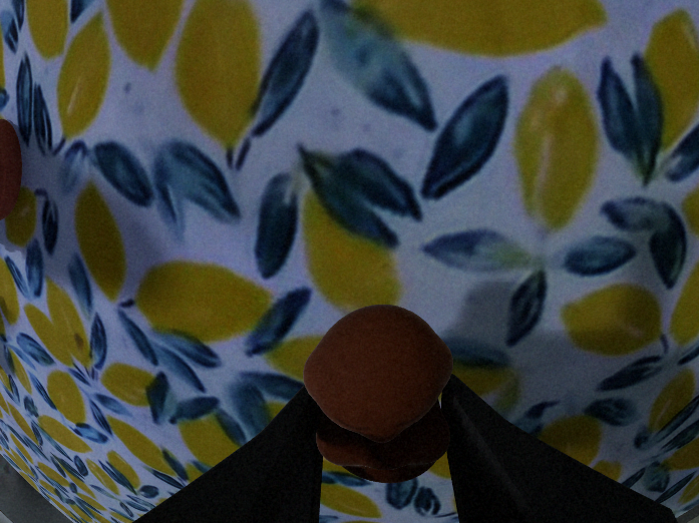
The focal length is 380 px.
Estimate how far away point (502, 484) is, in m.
0.055
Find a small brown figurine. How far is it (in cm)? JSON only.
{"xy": [373, 407], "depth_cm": 6.9}
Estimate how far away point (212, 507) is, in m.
0.045
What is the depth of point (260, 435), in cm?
7.0
